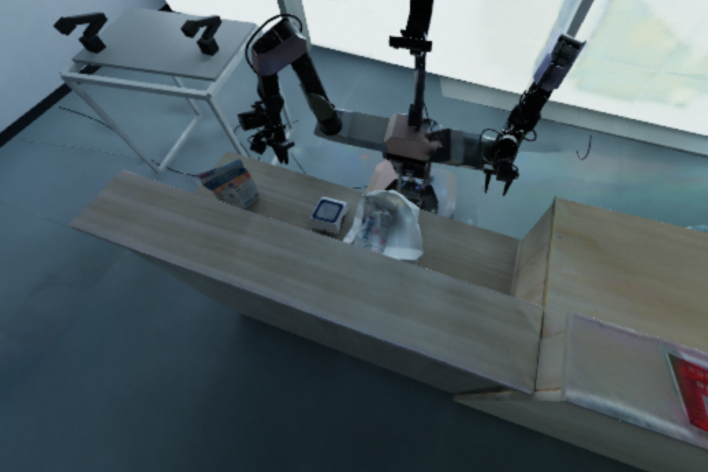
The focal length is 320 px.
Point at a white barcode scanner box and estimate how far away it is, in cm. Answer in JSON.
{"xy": [330, 220], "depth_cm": 107.3}
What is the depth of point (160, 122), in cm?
237.3
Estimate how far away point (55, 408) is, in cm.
148.5
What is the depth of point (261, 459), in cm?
141.2
